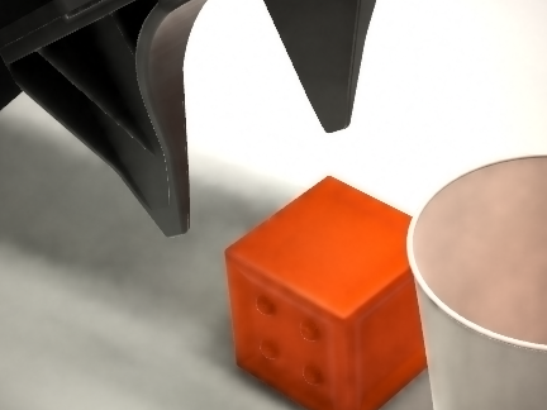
depth order the orange-red block at pixel 345,352 vs the spot at pixel 353,129 - farther - the spot at pixel 353,129
estimated 3D distance, the pinkish cup at pixel 512,243 to the orange-red block at pixel 345,352 - 7 centimetres
which nearer the spot at pixel 165,151 vs the spot at pixel 305,185 - the spot at pixel 165,151
front-most of the spot at pixel 523,12, the spot at pixel 85,362 - the spot at pixel 85,362
the pinkish cup at pixel 512,243 z distance from camera - 48 centimetres
the spot at pixel 85,362 → the spot at pixel 353,129 length - 17 centimetres
